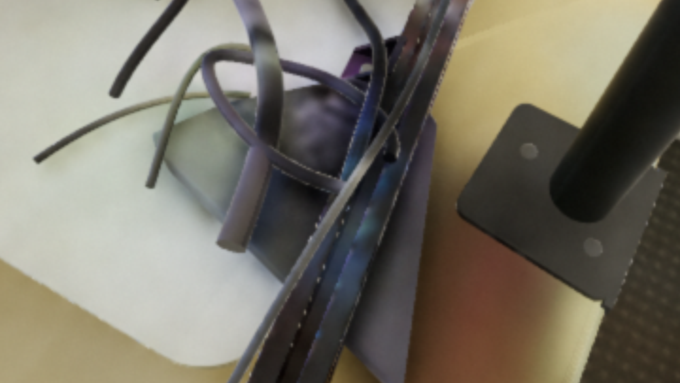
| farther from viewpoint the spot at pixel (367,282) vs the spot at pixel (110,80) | The spot at pixel (110,80) |
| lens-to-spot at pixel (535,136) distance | 31.1 centimetres |
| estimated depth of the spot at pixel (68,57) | 31.9 centimetres |
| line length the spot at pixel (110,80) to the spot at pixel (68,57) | 2.5 centimetres |
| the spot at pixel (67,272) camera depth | 27.2 centimetres |
